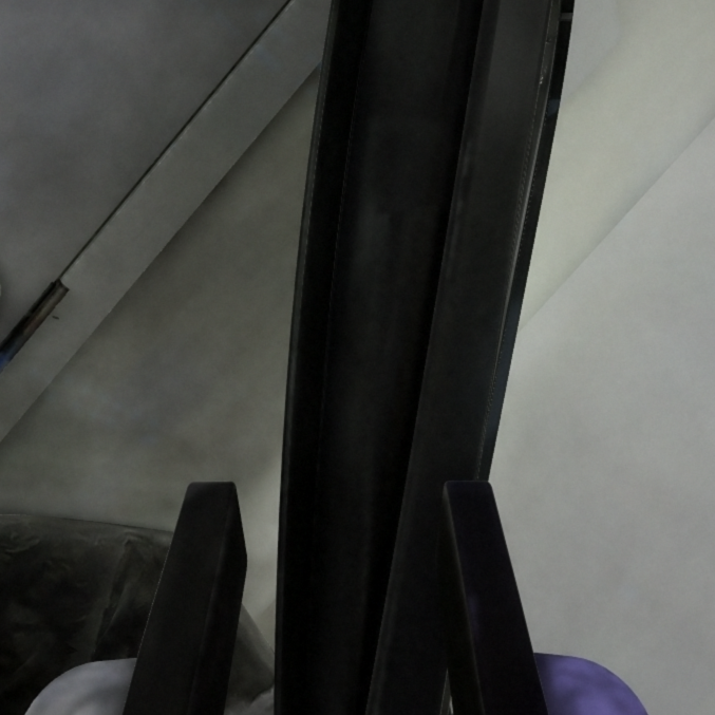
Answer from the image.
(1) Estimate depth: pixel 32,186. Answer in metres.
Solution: 0.418
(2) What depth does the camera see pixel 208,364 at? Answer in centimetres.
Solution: 62.3
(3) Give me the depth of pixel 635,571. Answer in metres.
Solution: 0.774
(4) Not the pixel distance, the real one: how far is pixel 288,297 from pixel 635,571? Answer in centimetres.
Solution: 55.9
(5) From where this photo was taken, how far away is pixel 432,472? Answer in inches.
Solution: 4.7
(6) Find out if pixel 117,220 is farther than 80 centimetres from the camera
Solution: no
